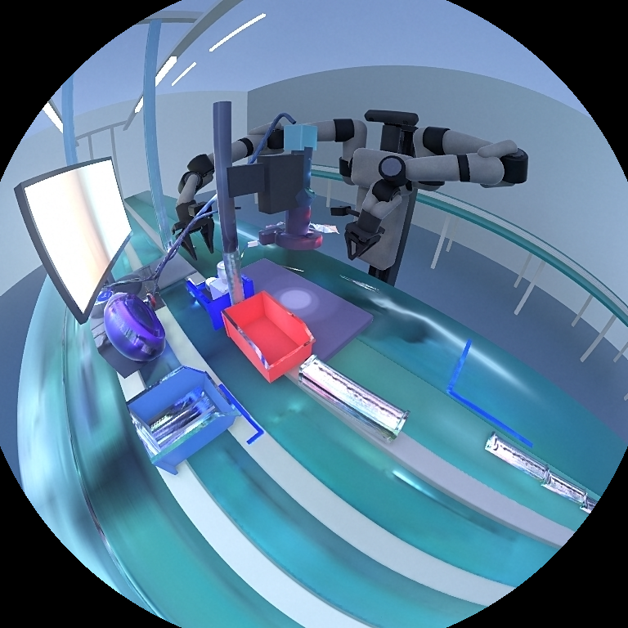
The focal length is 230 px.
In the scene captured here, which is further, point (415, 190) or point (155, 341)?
point (415, 190)

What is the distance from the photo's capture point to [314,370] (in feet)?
1.212

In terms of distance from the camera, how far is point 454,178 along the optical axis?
0.376 m

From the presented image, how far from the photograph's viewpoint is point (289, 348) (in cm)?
46.0

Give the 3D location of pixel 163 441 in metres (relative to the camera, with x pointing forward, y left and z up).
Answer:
(0.271, 0.230, -0.196)

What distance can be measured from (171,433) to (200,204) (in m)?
0.436

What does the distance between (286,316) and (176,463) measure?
1.076ft

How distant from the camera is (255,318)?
51.1 centimetres

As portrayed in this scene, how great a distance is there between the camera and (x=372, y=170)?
60.6 centimetres

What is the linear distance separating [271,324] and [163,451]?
0.341 m

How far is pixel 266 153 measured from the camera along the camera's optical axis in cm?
61.8

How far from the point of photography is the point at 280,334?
19.24 inches

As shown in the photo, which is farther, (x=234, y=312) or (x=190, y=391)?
(x=234, y=312)

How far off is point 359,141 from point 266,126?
0.305m

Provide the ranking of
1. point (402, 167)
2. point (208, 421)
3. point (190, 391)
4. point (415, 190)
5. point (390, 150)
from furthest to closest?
point (415, 190), point (390, 150), point (402, 167), point (190, 391), point (208, 421)

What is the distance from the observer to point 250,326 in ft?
1.641

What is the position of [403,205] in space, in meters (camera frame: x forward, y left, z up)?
(0.662, -0.288, 0.348)
